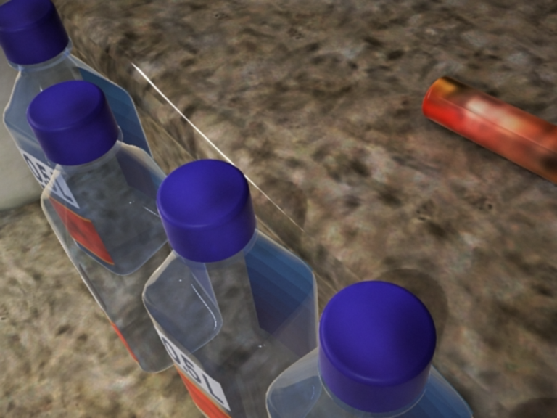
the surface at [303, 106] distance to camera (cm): 29.6
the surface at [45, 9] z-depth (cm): 26.2
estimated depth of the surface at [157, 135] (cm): 39.0
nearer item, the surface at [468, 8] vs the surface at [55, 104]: surface at [55, 104]
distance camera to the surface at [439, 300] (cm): 21.7
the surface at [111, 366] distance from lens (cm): 33.7
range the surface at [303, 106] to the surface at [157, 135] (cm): 13.5
